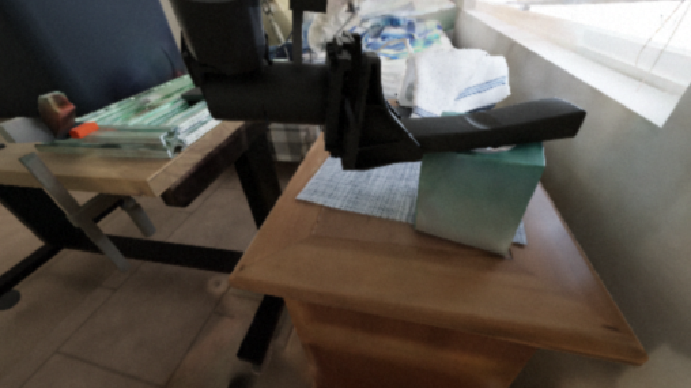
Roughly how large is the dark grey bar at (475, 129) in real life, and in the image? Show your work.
Actual size: about 17.2 cm
Edges: (413, 138), (586, 114)
Size in pixels = sqrt((586 - 413)^2 + (138 - 114)^2) = 175 px
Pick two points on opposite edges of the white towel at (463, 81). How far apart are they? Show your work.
Actual size: about 21.0 cm
Edges: (413, 84), (508, 79)
Size in pixels = sqrt((508 - 413)^2 + (84 - 79)^2) = 95 px
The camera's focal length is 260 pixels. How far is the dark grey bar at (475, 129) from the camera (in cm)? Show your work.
Depth = focal length * actual size / size in pixels = 260 * 17.2 / 175 = 25.6 cm
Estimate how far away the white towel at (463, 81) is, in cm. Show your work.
Depth = focal length * actual size / size in pixels = 260 * 21.0 / 95 = 57.5 cm
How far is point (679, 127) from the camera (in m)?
0.29
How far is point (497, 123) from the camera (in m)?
0.27
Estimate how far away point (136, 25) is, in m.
0.67
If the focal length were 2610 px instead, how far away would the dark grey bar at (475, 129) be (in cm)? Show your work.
Depth = focal length * actual size / size in pixels = 2610 * 17.2 / 175 = 256.5 cm
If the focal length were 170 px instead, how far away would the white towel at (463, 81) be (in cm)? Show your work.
Depth = focal length * actual size / size in pixels = 170 * 21.0 / 95 = 37.6 cm
